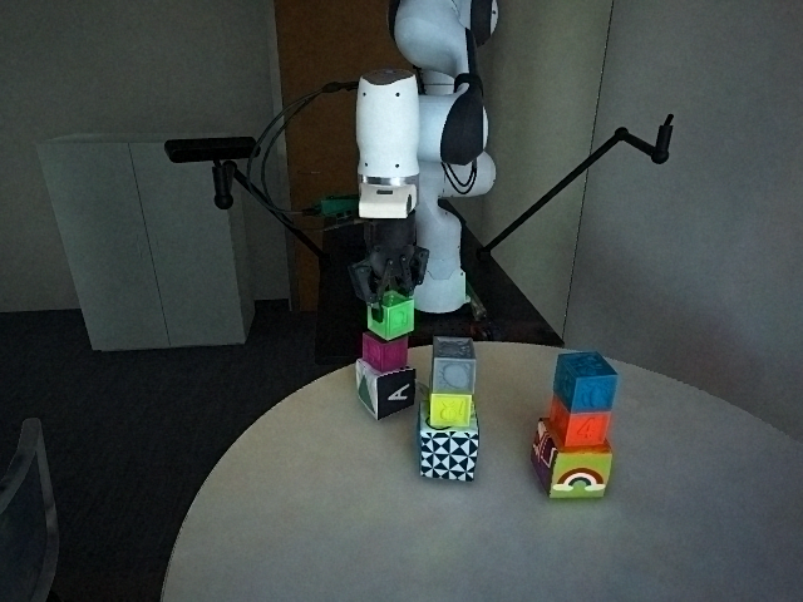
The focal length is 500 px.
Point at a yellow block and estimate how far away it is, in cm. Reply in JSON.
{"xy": [446, 414], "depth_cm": 67.8}
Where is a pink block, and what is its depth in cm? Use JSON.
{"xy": [373, 343], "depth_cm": 80.8}
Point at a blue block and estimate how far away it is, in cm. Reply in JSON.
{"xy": [584, 391], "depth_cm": 62.1}
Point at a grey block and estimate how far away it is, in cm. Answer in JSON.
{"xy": [448, 351], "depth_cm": 65.5}
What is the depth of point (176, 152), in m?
0.892
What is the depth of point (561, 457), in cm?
64.2
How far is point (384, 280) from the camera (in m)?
0.752
